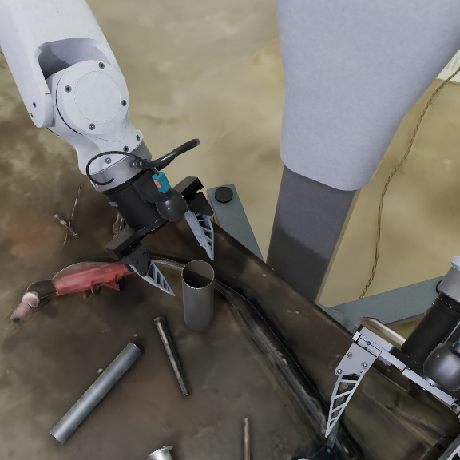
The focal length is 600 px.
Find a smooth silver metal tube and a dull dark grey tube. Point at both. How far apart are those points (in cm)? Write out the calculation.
Smooth silver metal tube: pixel (82, 405), depth ≈ 77.6 cm
Dull dark grey tube: pixel (199, 277), depth ≈ 79.0 cm
Gap in the image plane ≈ 22.5 cm
Depth gap = 79.0 − 77.6 = 1.4 cm
Straight-line distance = √(gap in the image plane² + depth gap²) = √(22.5² + 1.4²) = 22.5 cm
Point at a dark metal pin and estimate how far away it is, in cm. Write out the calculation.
Position in the image: (173, 362)
Opposite edges: (157, 317), (186, 396)
Apparent size = √((186 − 157)² + (396 − 317)²) = 84 px
True size ≈ 11.7 cm
Distance = focal length × true size / apparent size = 600 × 11.7 / 84 = 83.6 cm
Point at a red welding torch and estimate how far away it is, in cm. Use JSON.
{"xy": [95, 275], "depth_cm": 87.0}
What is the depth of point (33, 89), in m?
0.620
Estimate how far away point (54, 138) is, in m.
1.059
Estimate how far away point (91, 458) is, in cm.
76.2
